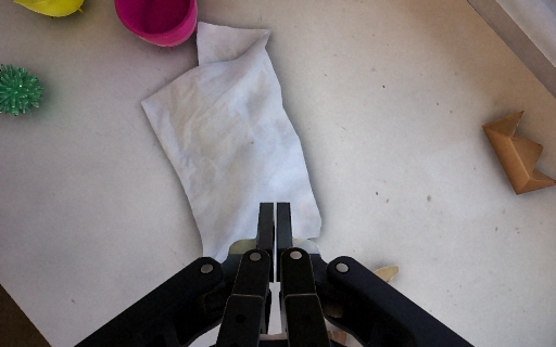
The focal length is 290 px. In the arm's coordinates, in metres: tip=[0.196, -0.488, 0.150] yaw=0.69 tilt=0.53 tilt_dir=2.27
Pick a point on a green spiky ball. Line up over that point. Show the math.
Green spiky ball: pixel (24, 92)
Going straight down, the gripper lands at: (276, 207)
Offset right in the picture ≈ -0.195 m
Offset up in the picture ≈ 0.088 m
Picture right, in the arm's axes = (cos(yaw), sin(yaw)) = (cos(0.69), sin(0.69)) = (0.771, 0.637)
Picture up, in the arm's axes = (-sin(yaw), cos(yaw)) = (-0.637, 0.771)
Move = offset right * picture right + offset up * picture up = -0.195 * (0.771, 0.637) + 0.088 * (-0.637, 0.771) = (-0.206, -0.056) m
Target = tip + move = (0.196, -0.488) + (-0.206, -0.056) = (-0.010, -0.544) m
Distance to move = sqrt((-0.206)^2 + (-0.056)^2) = 0.213 m
Already lined up (within 0.02 m)? 0.213 >= 0.02, so no
